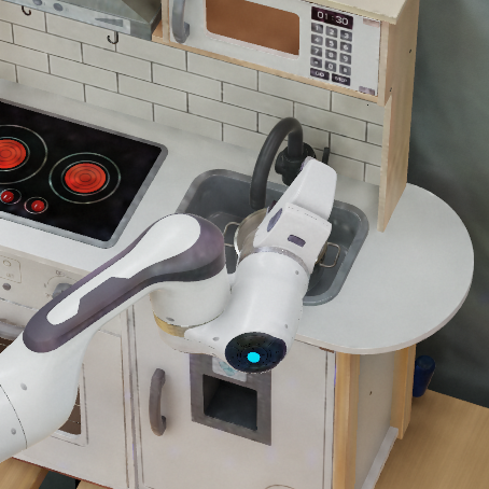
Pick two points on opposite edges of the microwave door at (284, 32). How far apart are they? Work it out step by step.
Physical span ≈ 26.2 cm
Edges: (169, 2), (380, 58)
Span in the image = sqrt((380 - 169)^2 + (58 - 2)^2) = 218 px
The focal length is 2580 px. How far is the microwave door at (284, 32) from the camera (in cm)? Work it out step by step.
Distance = focal length * physical span / span in the image = 2580 * 26.2 / 218 = 310.1 cm
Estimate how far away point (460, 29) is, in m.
3.191
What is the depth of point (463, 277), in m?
3.295
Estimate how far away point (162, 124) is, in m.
3.463
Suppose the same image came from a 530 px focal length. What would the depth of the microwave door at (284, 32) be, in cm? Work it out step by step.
Distance = focal length * physical span / span in the image = 530 * 26.2 / 218 = 63.7 cm
